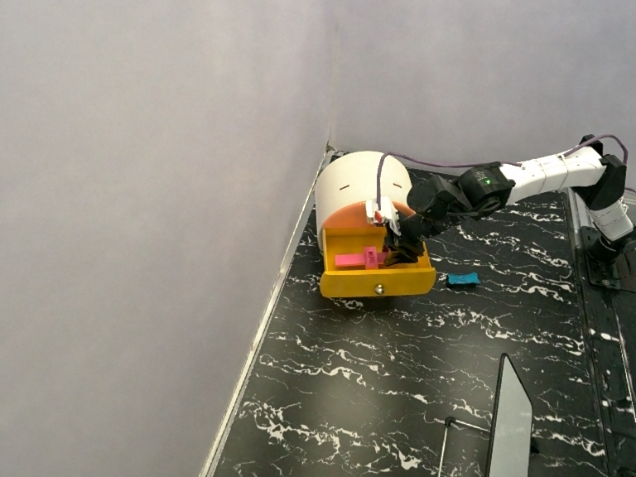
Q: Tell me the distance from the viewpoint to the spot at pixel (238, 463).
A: 29.8 inches.
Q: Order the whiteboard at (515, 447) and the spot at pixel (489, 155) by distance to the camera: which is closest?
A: The whiteboard at (515, 447).
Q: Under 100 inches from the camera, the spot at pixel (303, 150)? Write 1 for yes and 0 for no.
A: 1
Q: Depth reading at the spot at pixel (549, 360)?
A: 35.1 inches.
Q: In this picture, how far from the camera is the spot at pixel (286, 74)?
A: 32.8 inches.
